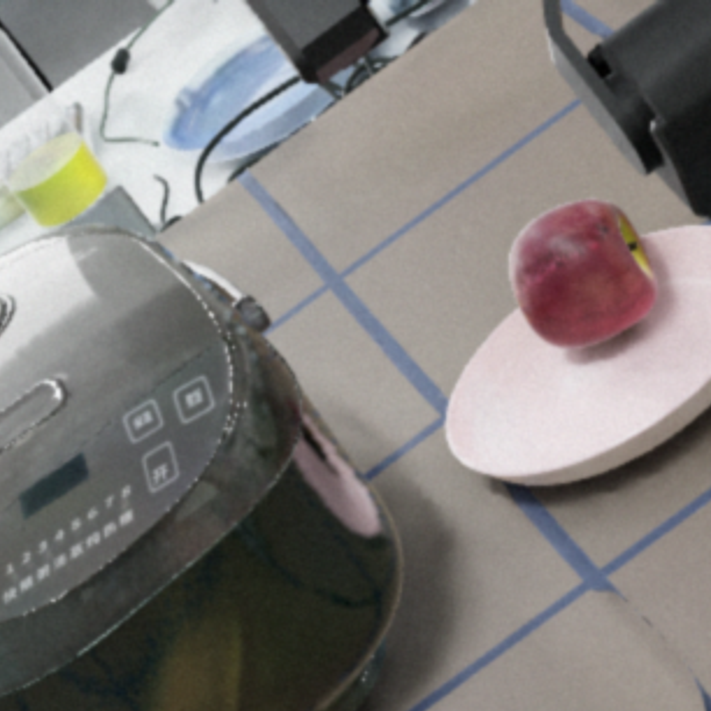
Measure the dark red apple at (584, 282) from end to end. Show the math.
True size ≈ 7.7 cm
Edge pixels: (548, 210), (611, 336)
Size in the image = sqrt((611 - 548)^2 + (336 - 210)^2) = 141 px
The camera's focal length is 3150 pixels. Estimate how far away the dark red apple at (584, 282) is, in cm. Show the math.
Depth = focal length * true size / size in the image = 3150 * 7.7 / 141 = 172.0 cm
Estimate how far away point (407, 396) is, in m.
1.83
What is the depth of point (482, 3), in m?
2.20
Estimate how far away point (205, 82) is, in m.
2.54
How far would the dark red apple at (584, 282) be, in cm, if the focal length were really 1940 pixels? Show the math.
Depth = focal length * true size / size in the image = 1940 * 7.7 / 141 = 105.9 cm
